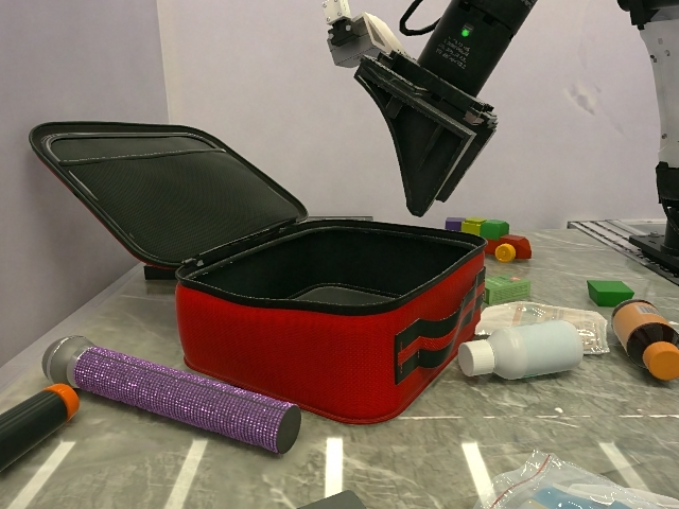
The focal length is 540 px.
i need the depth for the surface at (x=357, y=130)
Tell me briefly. Depth: 39.8 in.
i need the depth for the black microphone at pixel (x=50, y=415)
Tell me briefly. Depth: 15.3 in.
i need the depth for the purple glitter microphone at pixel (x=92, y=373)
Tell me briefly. Depth: 16.9 in.
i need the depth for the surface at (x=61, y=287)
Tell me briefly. Depth: 25.1 in.
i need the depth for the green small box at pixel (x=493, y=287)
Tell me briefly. Depth: 25.0 in.
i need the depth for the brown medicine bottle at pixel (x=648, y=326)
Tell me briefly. Depth: 18.6 in.
